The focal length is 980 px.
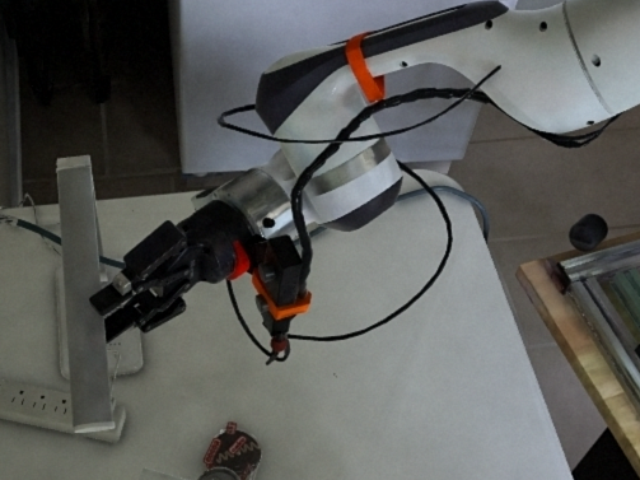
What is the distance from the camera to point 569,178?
2.633 meters

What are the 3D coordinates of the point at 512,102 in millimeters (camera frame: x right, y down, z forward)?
(168, -120, 862)

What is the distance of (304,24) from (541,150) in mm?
927

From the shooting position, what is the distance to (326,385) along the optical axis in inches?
53.10

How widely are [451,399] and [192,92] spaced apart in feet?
3.500

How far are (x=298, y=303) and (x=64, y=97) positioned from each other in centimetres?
181.1

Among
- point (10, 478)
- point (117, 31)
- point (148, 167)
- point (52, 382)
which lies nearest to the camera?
point (10, 478)

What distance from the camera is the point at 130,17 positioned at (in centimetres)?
273.6

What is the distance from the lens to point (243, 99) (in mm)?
2194

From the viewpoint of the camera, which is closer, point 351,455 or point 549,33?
point 549,33

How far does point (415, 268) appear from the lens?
1.482m

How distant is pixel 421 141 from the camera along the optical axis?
241.1 cm

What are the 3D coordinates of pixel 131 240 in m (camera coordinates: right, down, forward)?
(-0.282, 0.000, 1.455)

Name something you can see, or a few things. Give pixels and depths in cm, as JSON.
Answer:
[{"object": "white power strip", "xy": [33, 409], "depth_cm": 124.7}]

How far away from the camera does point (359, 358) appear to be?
1.379 metres

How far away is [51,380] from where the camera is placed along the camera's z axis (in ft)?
4.288

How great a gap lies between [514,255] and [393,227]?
1013 millimetres

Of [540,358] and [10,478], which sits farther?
[540,358]
